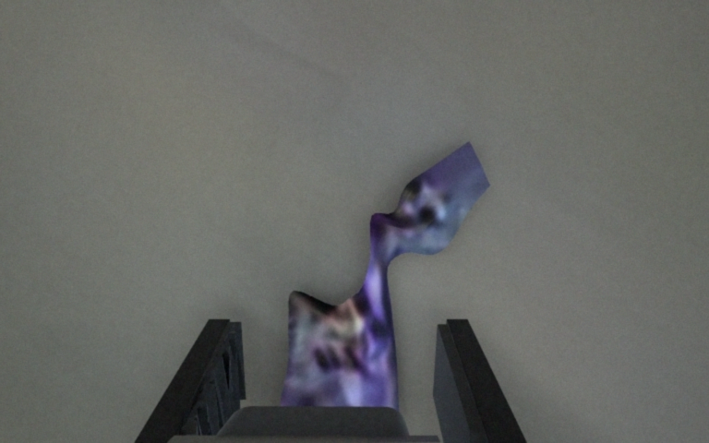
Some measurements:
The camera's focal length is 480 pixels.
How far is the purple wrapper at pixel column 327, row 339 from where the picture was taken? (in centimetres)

16.1 cm

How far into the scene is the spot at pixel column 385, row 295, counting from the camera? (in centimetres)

17.2 cm

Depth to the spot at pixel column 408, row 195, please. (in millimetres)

173 mm

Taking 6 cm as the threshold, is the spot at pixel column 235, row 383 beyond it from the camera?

yes

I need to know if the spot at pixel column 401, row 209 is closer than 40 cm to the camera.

yes

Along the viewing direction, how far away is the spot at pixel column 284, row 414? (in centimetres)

6.1 cm

